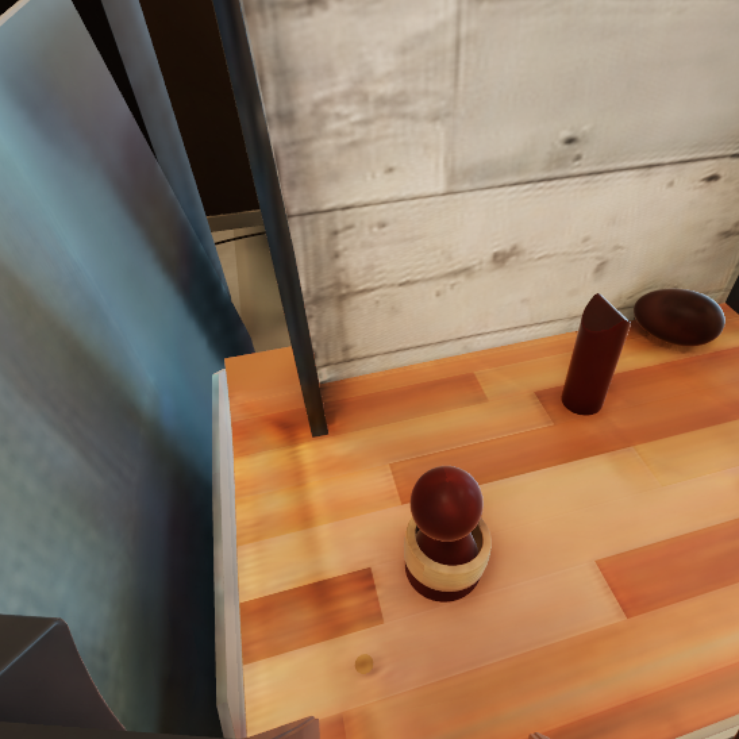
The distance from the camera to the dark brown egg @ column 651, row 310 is 35.4 centimetres.
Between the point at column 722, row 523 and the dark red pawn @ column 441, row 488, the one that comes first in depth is the dark red pawn @ column 441, row 488.
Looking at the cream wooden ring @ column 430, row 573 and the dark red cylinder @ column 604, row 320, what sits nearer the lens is the cream wooden ring.
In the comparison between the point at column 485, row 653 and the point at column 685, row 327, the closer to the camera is the point at column 485, row 653.
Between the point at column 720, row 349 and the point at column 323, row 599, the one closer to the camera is the point at column 323, row 599.
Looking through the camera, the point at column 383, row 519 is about 28.1 centimetres away.
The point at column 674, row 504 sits 27.1 centimetres from the camera.
